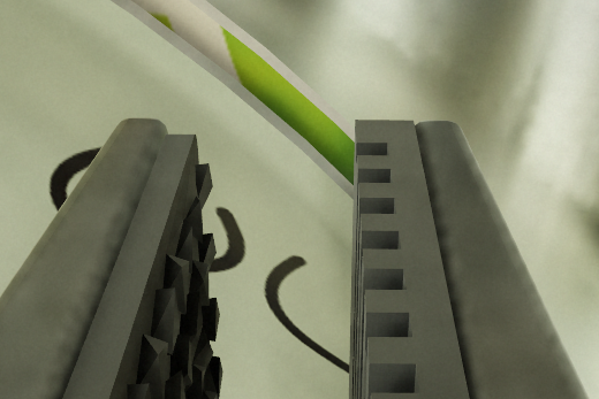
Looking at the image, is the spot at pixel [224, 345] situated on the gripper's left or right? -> Pretty sure it's left.
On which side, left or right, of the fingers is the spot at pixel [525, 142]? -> I'd say right.
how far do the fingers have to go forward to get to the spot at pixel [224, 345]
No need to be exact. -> Roughly 4 centimeters ahead of the tips.
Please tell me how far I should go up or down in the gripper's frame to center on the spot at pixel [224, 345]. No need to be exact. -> Shift 4 centimeters down.
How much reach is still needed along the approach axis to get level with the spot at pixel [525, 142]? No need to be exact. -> Still 5 centimeters.
